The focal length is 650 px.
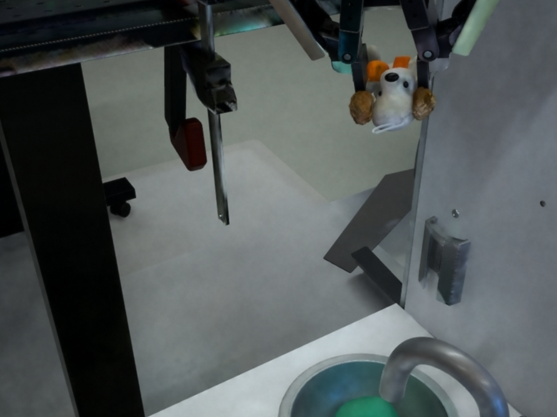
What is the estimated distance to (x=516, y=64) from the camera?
18.89 inches

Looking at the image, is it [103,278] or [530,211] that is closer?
[530,211]

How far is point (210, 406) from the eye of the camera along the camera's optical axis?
598mm

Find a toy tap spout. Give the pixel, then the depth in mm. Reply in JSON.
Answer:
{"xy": [412, 354], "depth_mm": 448}

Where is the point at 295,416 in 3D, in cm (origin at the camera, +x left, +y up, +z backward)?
(-1.5, -19.4, -60.5)

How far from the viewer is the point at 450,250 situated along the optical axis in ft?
1.91

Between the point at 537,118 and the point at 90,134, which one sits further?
the point at 90,134

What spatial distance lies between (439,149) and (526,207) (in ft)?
0.33

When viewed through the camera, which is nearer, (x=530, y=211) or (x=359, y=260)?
(x=530, y=211)

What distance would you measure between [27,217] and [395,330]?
392mm

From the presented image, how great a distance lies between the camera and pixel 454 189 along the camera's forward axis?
0.58 m

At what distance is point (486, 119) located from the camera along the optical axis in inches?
20.53

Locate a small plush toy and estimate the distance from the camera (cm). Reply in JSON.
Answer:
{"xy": [399, 79], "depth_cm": 39.2}

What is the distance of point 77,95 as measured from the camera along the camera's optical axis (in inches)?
24.44

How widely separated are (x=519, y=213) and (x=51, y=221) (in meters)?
0.45

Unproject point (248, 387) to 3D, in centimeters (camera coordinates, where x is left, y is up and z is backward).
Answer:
(2.8, -17.0, -61.6)

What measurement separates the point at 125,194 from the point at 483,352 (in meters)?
1.15

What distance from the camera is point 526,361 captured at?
0.56 meters

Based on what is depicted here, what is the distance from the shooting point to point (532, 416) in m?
0.58
